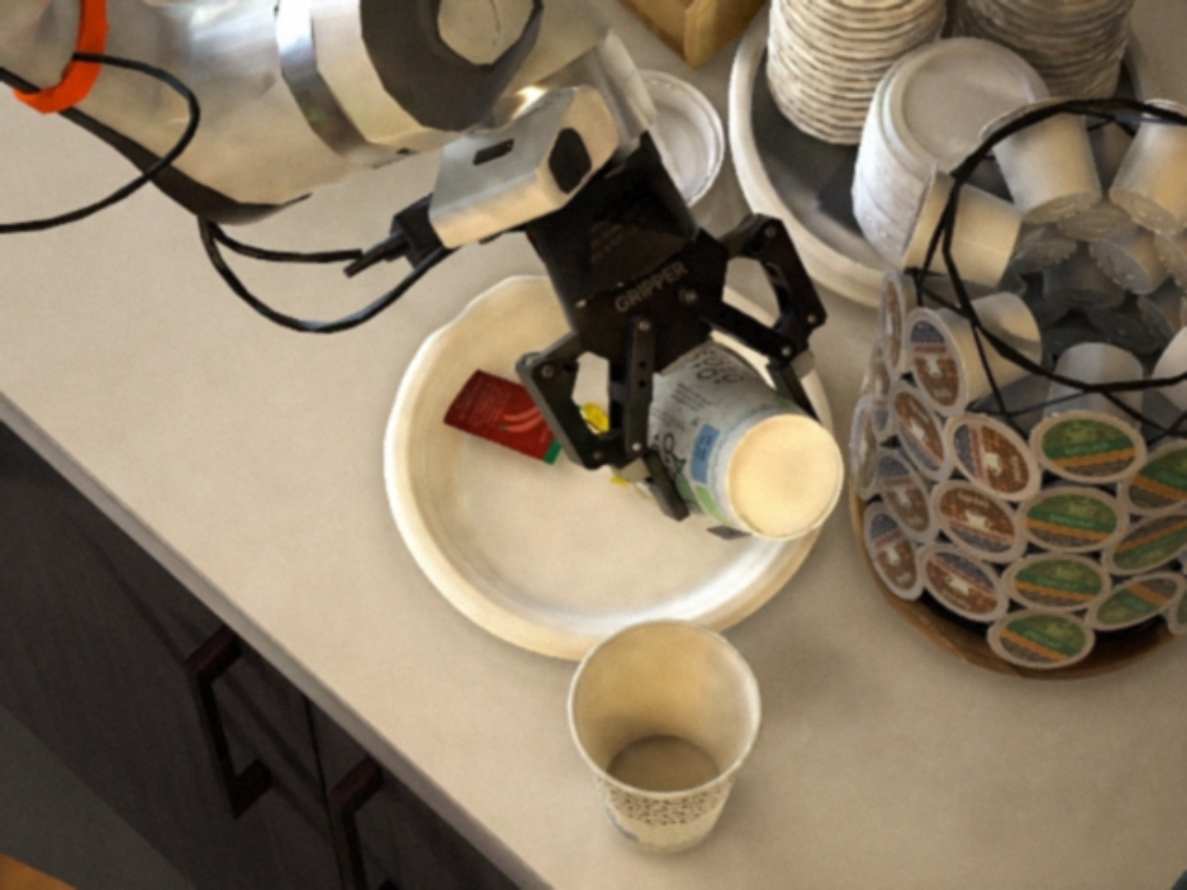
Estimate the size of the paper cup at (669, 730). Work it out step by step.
Real span ≈ 8.6 cm
Edge pixels: (589, 765), (761, 691)
Apparent span = sqrt((761 - 589)^2 + (765 - 691)^2) = 187 px
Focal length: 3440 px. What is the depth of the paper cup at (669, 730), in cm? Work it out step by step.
Depth = focal length * real span / apparent span = 3440 * 8.6 / 187 = 158.2 cm
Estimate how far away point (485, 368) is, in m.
1.760
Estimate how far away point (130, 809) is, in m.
2.404
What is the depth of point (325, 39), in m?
1.431
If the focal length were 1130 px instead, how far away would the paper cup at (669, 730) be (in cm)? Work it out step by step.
Depth = focal length * real span / apparent span = 1130 * 8.6 / 187 = 52.0 cm
